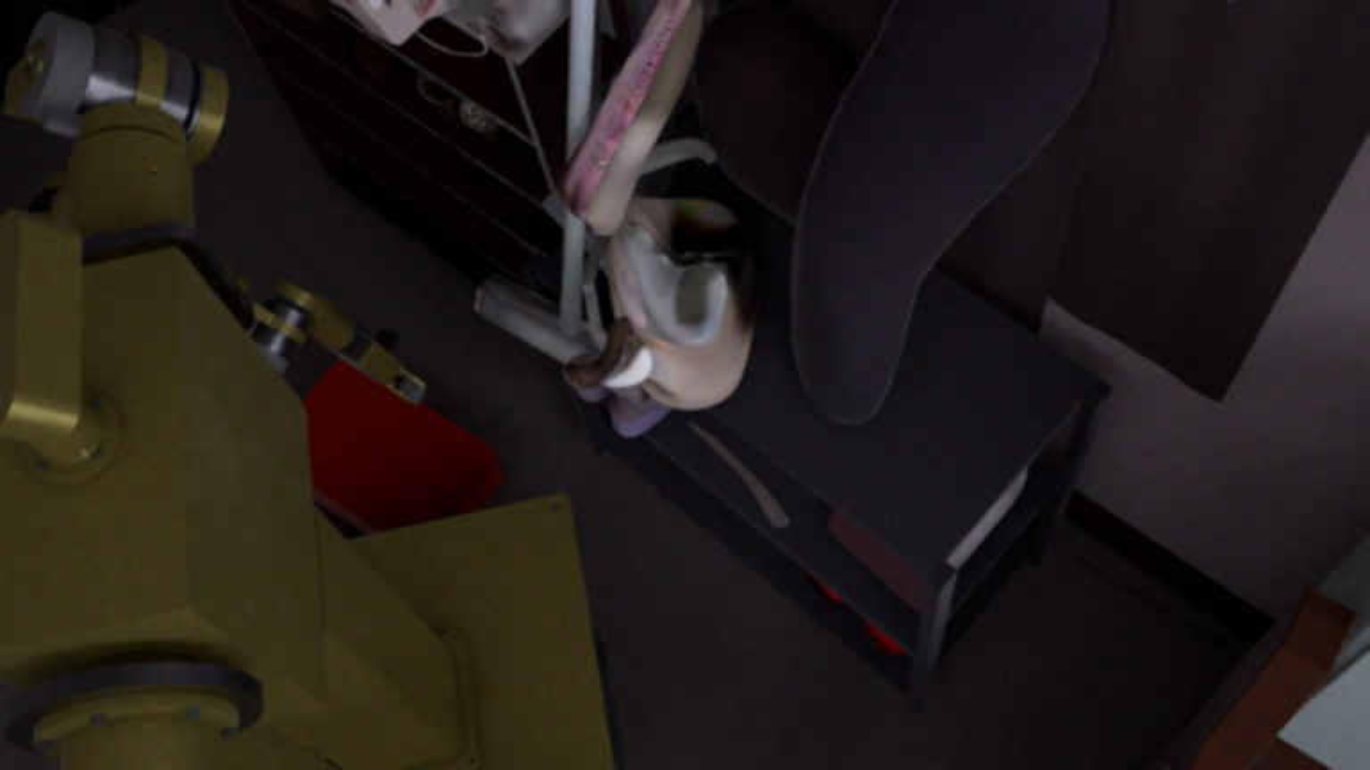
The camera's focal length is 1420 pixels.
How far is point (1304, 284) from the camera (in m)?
1.331
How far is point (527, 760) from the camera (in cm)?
174.6
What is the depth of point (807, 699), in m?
2.028
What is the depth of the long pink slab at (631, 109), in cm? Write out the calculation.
Actual size ~ 6.3 cm
Edges: (606, 98), (664, 124)
Size in pixels = sqrt((664 - 606)**2 + (124 - 98)**2) = 64 px
Distance = focal length * actual size / size in pixels = 1420 * 6.3 / 64 = 139.8 cm
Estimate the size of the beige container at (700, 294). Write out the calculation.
Actual size ~ 23.2 cm
Edges: (649, 394), (688, 198)
Size in pixels = sqrt((688 - 649)**2 + (394 - 198)**2) = 200 px
